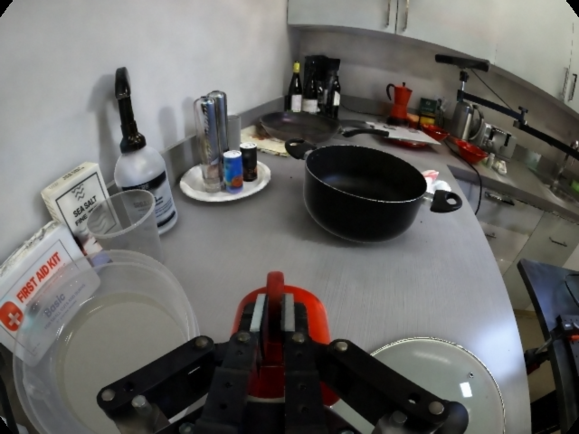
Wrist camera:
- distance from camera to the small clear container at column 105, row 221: 317 mm
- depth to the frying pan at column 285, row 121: 987 mm
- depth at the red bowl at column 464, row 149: 832 mm
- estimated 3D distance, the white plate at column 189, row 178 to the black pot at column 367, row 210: 440 mm
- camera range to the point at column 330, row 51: 1201 mm
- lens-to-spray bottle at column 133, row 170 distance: 333 mm
